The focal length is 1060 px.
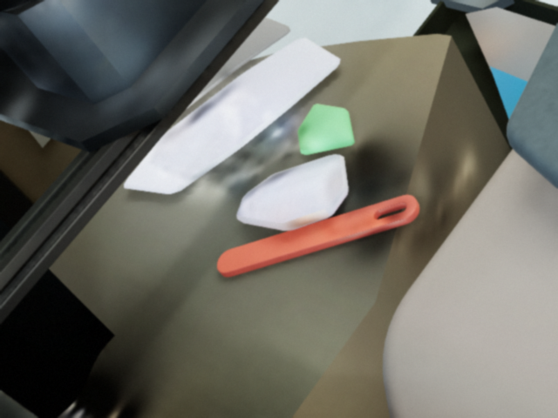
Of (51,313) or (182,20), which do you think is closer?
(182,20)

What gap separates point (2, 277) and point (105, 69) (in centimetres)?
11.6

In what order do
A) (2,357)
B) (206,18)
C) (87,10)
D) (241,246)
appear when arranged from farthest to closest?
1. (241,246)
2. (2,357)
3. (206,18)
4. (87,10)

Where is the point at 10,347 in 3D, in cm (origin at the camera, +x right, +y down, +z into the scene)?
(-19.7, 10.2, 78.3)

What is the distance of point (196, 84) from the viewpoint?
562mm

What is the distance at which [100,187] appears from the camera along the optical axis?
0.54 metres

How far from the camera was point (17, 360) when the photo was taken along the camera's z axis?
791 mm

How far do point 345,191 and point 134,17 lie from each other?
1.001ft

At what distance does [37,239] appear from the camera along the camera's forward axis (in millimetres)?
521

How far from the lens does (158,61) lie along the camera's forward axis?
1.808 ft

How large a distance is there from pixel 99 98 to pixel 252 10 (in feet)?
0.30

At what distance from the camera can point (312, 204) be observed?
801mm

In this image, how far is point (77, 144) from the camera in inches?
21.45

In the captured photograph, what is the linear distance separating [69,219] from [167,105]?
0.08 meters

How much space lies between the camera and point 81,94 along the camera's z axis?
0.55 m

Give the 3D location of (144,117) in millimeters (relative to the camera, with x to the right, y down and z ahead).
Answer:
(-67, -45, 528)

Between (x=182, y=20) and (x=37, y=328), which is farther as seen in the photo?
(x=37, y=328)
